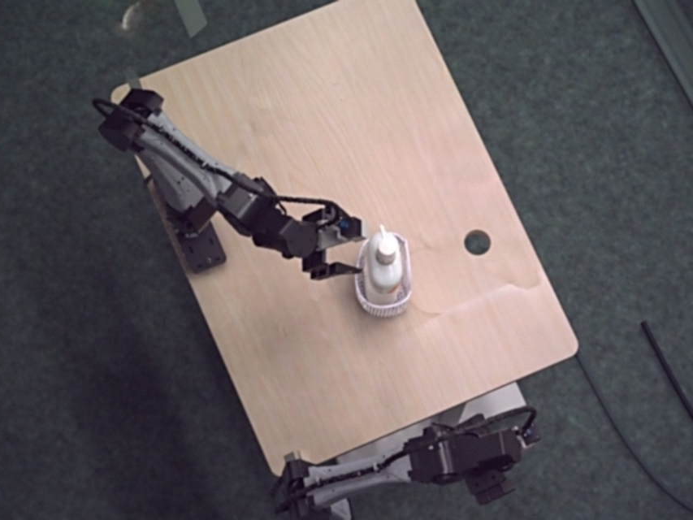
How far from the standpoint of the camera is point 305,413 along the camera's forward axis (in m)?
4.070

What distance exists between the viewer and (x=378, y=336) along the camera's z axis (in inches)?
162.00

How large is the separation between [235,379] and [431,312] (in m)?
0.379

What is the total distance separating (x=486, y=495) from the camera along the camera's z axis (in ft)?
12.019

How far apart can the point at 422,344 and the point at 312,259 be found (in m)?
0.356

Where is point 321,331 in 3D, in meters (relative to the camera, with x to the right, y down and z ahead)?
(-0.046, 0.129, 4.114)

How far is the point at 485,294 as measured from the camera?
4.145 metres

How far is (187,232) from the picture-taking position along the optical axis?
4.115m

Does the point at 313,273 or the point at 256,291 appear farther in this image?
the point at 256,291

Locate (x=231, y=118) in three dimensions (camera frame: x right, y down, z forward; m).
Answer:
(-0.213, -0.264, 4.222)

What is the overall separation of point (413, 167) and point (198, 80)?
0.435m

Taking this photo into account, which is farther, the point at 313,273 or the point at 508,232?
the point at 508,232

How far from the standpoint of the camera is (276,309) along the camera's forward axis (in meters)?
4.122

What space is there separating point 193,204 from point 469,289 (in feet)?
1.770

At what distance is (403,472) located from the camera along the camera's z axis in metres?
3.501

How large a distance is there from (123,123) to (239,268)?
0.488 m

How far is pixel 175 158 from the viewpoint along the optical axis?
3.755 meters

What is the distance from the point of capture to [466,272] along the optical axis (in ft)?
13.633

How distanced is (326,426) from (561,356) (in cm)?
44.8

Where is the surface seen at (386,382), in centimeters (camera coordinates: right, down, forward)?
(7.2, 22.0, 409.2)

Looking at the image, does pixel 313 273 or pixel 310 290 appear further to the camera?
pixel 310 290
